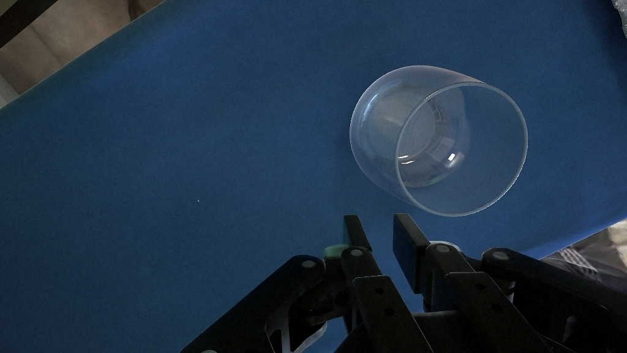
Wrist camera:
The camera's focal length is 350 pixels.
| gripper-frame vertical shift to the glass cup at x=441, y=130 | Up by 3.4 centimeters. |
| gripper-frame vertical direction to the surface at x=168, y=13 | Up. |
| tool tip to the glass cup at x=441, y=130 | 13.8 centimeters. |
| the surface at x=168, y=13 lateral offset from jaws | Left by 13.5 centimeters. |
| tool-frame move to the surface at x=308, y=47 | Left by 3.2 centimeters, up by 9.7 centimeters and forward by 12.1 centimeters. |
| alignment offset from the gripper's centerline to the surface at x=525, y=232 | Right by 16.0 centimeters and down by 5.7 centimeters. |
